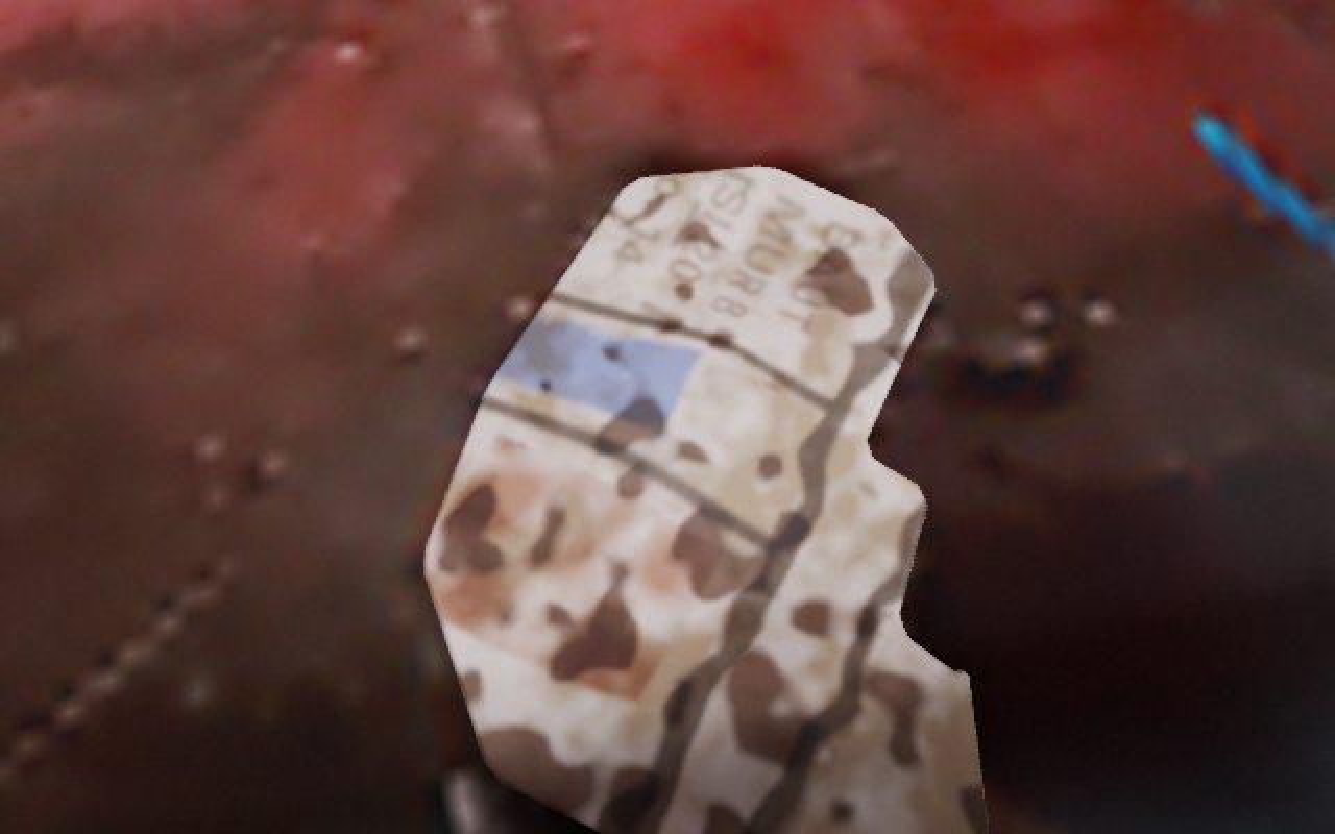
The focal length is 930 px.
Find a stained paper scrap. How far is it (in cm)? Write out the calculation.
Position in the image: (722, 330)
Opposite edges: (425, 544), (921, 494)
Size in pixels = sqrt((921 - 425)**2 + (544 - 494)**2) = 499 px
Actual size ~ 7.4 cm
Distance from the camera = focal length * actual size / size in pixels = 930 * 7.4 / 499 = 13.8 cm
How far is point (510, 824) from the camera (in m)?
0.130
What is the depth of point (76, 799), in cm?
13.4
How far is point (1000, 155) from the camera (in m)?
0.160
